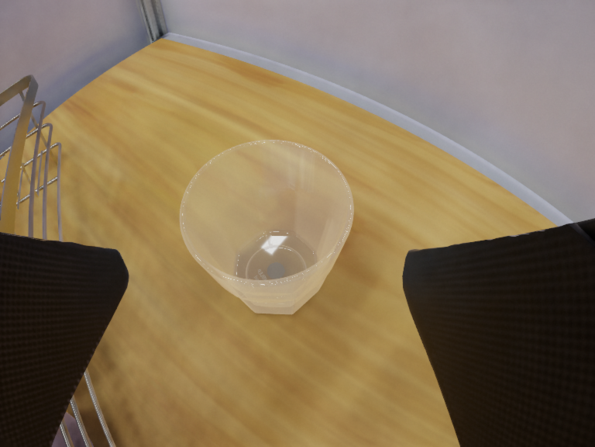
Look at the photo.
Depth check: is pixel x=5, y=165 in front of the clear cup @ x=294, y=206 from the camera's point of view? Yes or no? No
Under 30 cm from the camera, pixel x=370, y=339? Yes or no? Yes
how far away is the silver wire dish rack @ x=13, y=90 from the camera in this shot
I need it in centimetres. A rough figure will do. Approximately 20 cm.
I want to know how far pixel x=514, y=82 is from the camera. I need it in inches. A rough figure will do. 9 in.
